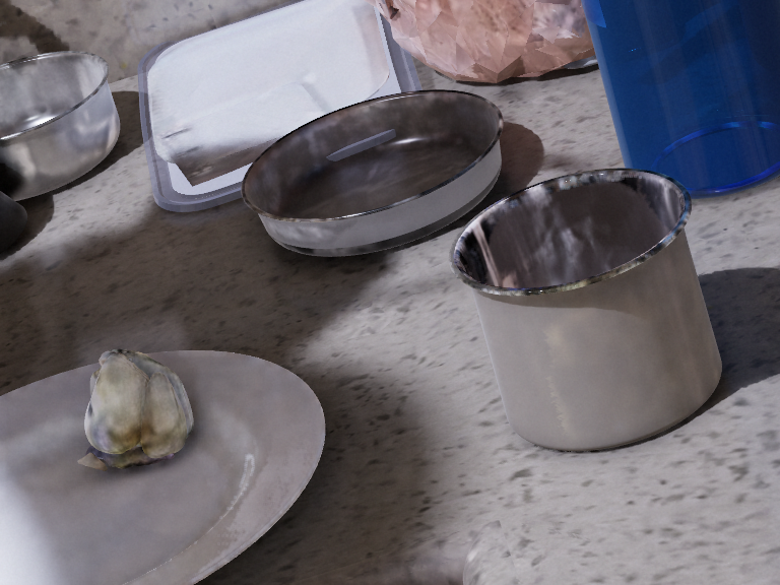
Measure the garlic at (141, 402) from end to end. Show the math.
True size ≈ 4.7 cm
Endpoints: (132, 466), (149, 357)
Size in pixels = √((149 - 132)² + (466 - 357)²) = 110 px
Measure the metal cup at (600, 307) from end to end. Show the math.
True size ≈ 8.9 cm
Endpoints: (487, 345), (697, 275)
Size in pixels = √((697 - 487)² + (345 - 275)²) = 221 px
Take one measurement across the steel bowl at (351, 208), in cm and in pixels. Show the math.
True size ≈ 12.7 cm
Endpoints: (257, 214), (501, 133)
Size in pixels = √((501 - 257)² + (214 - 133)²) = 257 px
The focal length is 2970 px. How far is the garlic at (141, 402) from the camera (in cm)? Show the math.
Distance = focal length × true size / size in pixels = 2970 × 4.7 / 110 = 126.9 cm
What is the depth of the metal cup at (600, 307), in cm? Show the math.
Distance = focal length × true size / size in pixels = 2970 × 8.9 / 221 = 119.6 cm
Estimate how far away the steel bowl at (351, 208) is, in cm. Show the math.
Distance = focal length × true size / size in pixels = 2970 × 12.7 / 257 = 146.8 cm
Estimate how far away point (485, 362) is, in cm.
129.0
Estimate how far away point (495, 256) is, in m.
1.236
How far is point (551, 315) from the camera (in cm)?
116.9
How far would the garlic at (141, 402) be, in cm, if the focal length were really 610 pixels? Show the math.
Distance = focal length × true size / size in pixels = 610 × 4.7 / 110 = 26.1 cm
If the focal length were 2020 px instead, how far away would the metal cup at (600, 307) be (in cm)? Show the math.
Distance = focal length × true size / size in pixels = 2020 × 8.9 / 221 = 81.3 cm
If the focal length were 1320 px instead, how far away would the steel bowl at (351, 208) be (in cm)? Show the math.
Distance = focal length × true size / size in pixels = 1320 × 12.7 / 257 = 65.2 cm
